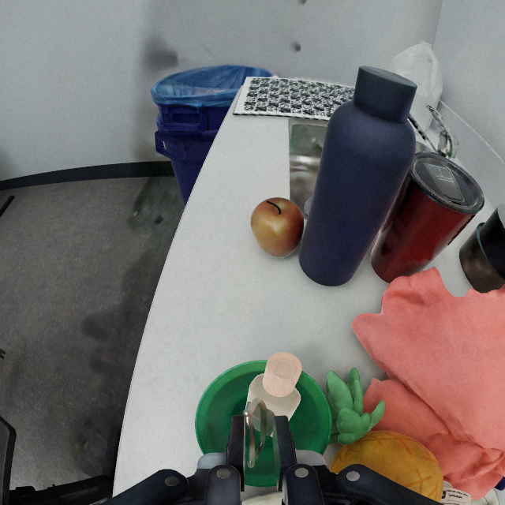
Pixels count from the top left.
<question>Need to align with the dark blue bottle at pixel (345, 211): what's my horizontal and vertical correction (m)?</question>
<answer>right 0.07 meters, then up 0.12 meters</answer>
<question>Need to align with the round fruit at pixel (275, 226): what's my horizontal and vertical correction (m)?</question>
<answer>right 0.02 meters, then up 0.12 meters</answer>
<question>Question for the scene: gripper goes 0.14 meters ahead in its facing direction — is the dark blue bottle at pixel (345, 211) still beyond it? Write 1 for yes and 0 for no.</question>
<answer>0</answer>
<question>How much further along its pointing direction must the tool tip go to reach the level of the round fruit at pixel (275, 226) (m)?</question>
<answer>roughly 0.16 meters</answer>
